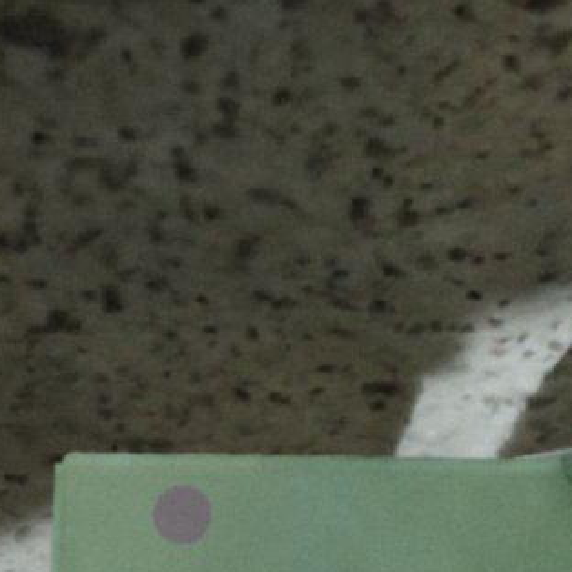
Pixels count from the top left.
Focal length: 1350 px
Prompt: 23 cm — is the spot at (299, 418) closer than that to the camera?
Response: No.

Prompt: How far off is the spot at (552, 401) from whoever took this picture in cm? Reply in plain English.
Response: The depth of the spot at (552, 401) is 29.1 cm.

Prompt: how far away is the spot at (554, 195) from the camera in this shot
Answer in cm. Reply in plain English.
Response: Looking through the camera, the spot at (554, 195) is about 24.9 cm away.

